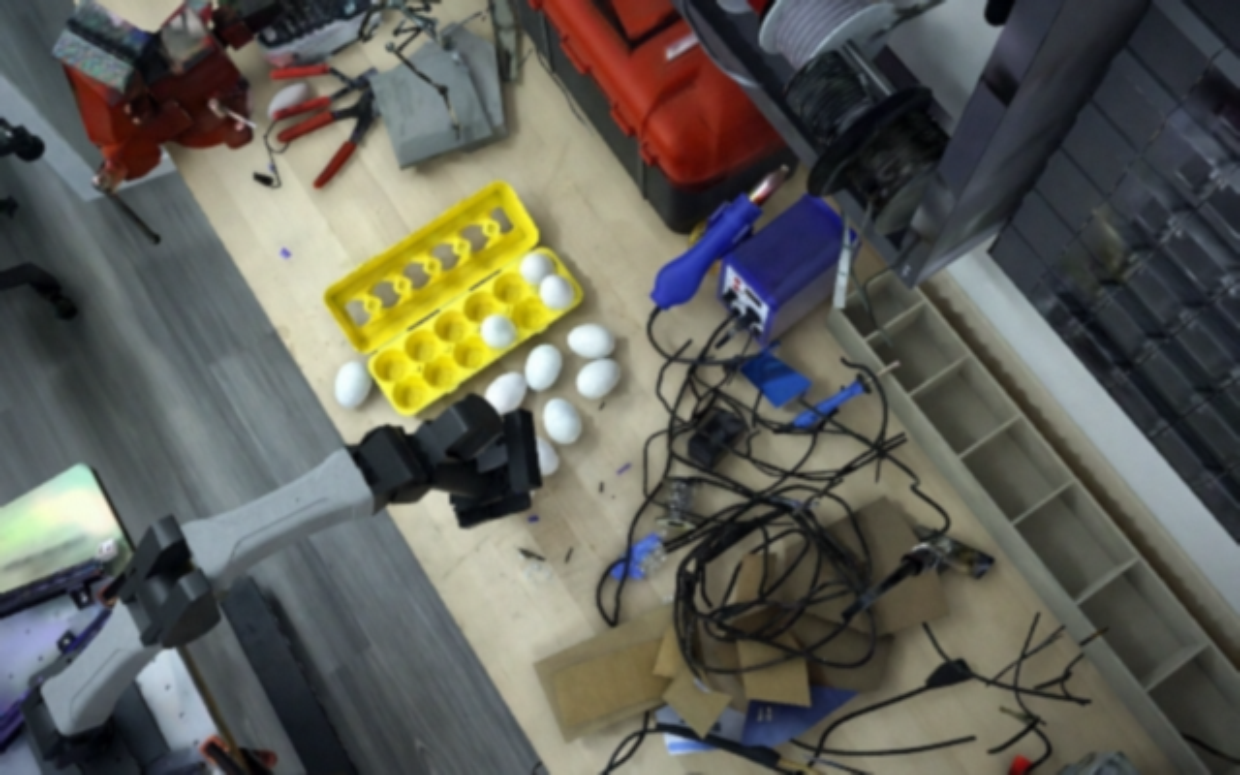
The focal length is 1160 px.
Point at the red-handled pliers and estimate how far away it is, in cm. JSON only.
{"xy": [363, 123], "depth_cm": 166.9}
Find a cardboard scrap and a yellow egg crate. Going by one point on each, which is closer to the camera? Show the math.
Cardboard scrap: at (690, 710), depth: about 134.5 cm
Yellow egg crate: at (454, 355), depth: about 152.9 cm
Comparison: 134.5 < 152.9
Answer: cardboard scrap
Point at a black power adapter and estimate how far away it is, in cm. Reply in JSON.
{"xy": [729, 434], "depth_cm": 146.9}
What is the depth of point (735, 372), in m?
1.516
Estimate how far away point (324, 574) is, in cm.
240.5
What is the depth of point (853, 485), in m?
1.490
